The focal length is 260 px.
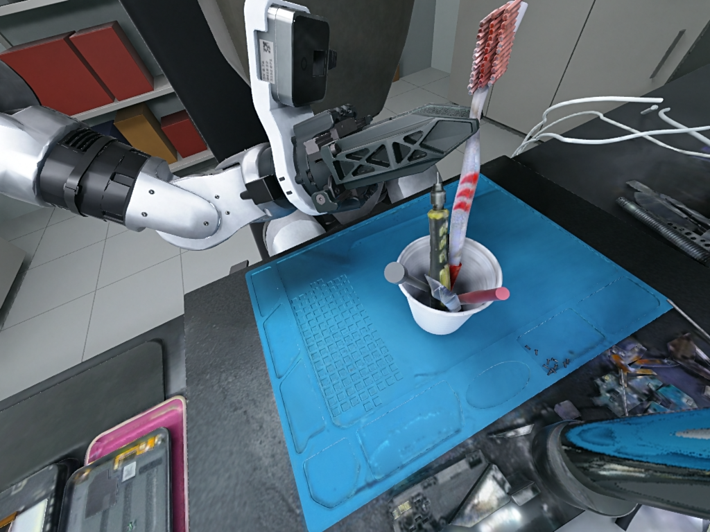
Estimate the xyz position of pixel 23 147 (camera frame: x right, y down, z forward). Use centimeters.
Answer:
(-19.0, -6.8, 14.7)

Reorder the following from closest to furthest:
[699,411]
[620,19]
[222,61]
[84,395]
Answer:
[699,411]
[84,395]
[222,61]
[620,19]

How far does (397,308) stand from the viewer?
0.794 ft

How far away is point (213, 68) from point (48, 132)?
585mm

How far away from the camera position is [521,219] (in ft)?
0.938

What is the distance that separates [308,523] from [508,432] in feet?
0.467

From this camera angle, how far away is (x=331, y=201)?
14.8 cm

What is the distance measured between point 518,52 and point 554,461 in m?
1.950

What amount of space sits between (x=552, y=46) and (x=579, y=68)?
178 mm

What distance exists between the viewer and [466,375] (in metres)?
0.198

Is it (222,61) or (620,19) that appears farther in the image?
(620,19)

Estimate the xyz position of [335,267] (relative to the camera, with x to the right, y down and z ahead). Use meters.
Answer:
(-0.022, 0.001, 0.283)

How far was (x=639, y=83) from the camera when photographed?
3.453 feet

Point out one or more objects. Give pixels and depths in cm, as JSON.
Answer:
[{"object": "circuit board", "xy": [615, 400], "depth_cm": 17.6}, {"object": "toothbrush", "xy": [495, 65], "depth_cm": 12.3}, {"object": "upright pole", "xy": [679, 460], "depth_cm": 8.6}]

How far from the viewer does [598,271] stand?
23.6 centimetres

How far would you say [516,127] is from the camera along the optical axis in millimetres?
1594

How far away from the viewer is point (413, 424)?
0.607 feet
